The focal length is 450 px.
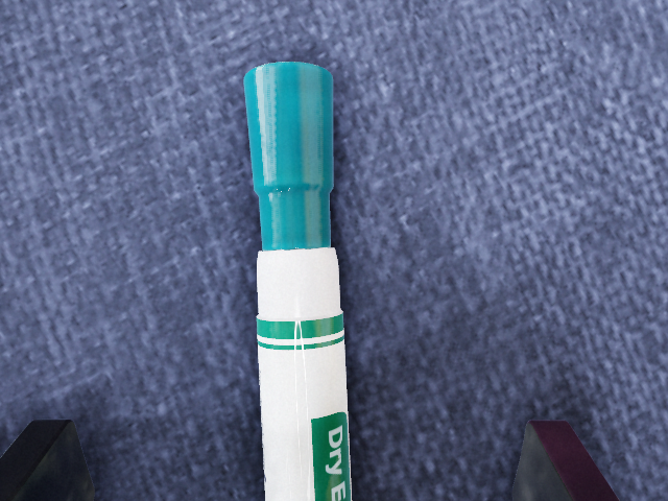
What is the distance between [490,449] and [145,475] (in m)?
0.077

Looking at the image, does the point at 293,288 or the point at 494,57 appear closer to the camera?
the point at 293,288

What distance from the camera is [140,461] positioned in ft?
0.321

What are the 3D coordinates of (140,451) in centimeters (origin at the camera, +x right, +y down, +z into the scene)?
(-4.2, 4.4, 9.8)

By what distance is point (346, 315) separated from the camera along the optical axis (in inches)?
3.96

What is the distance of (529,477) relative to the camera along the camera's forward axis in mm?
83

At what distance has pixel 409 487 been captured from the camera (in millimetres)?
102

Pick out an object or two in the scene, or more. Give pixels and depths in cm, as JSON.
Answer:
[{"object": "marker", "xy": [296, 307], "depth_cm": 8.2}]

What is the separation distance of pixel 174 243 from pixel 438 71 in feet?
0.232

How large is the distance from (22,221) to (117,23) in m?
0.047

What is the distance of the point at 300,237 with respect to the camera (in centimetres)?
8.4

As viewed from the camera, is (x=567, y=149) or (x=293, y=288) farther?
(x=567, y=149)

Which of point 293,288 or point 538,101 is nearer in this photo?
point 293,288

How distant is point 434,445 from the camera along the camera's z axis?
102 mm

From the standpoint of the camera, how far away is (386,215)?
0.101 m

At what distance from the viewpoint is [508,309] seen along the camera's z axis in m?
0.103

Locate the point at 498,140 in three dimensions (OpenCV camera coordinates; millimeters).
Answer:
(38, -25, 103)

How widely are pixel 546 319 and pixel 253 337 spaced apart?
0.067 meters
